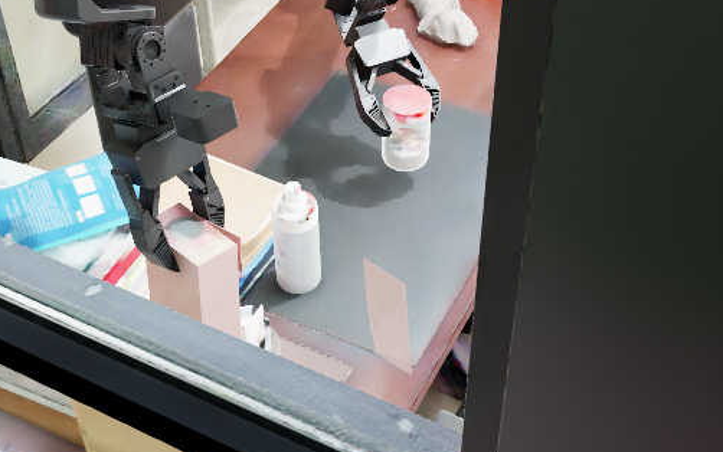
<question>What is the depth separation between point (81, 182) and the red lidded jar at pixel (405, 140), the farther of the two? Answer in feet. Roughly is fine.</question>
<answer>Relative to the camera, the red lidded jar at pixel (405, 140) is deeper than point (81, 182) by 1 ft.</answer>
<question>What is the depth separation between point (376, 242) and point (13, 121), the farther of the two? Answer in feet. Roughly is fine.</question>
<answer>Relative to the camera, point (13, 121) is deeper than point (376, 242) by 4 ft.</answer>
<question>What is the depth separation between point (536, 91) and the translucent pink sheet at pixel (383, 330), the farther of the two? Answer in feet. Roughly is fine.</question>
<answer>Relative to the camera, the translucent pink sheet at pixel (383, 330) is deeper than point (536, 91) by 3 ft.</answer>
